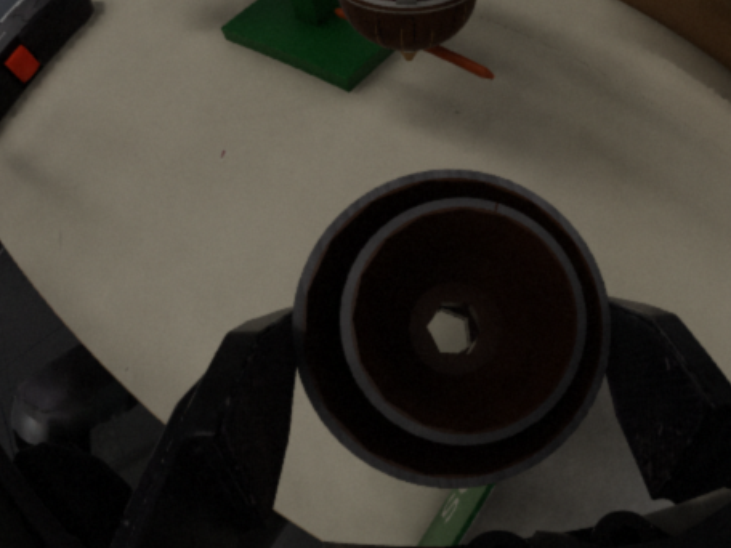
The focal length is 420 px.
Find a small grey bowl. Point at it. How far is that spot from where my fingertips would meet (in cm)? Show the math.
Where the fingertips would meet: pixel (451, 312), depth ~ 10.5 cm
Small grey bowl: pixel (502, 289), depth ~ 11.7 cm
Forward = object depth - fingertip depth = 11.7 - 10.5 = 1.2 cm
Right of the fingertips ~ 1.6 cm
Down from the fingertips ~ -0.6 cm
Distance = sqrt(forward**2 + right**2 + down**2) = sqrt(1.2**2 + 1.6**2 + (-0.6)**2) = 2.1 cm
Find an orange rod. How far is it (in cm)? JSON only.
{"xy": [473, 68], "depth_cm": 19.3}
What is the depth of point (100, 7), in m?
0.346
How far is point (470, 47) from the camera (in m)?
0.293
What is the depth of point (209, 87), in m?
0.290
